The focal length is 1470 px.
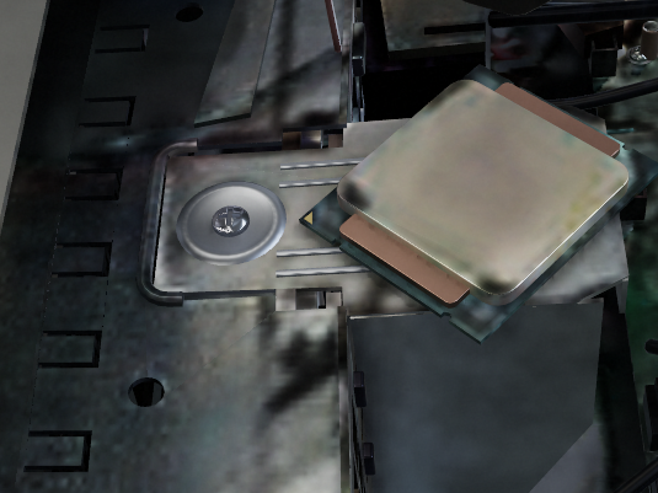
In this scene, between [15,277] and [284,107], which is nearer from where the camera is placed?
[15,277]

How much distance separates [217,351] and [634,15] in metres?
0.127

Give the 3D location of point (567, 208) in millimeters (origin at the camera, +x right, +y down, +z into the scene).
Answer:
(44, -7, 270)

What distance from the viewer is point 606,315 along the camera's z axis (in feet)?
1.234

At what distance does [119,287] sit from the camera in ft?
0.893

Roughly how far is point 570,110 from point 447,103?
0.082 ft

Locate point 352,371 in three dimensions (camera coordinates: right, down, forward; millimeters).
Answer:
(4, 23, 270)

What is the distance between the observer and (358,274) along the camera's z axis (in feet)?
0.888

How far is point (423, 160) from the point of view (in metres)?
0.281

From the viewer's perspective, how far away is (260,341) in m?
0.261

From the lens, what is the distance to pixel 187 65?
0.311 meters

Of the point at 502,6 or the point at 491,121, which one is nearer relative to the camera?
the point at 502,6

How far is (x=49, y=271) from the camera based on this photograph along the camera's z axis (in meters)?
0.276

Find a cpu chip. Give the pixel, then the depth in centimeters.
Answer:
(451, 240), 26.7 centimeters

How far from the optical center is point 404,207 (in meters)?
0.273

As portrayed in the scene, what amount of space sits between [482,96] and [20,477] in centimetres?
11.6

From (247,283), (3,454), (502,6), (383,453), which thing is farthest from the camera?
(383,453)

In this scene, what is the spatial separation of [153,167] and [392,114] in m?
0.084
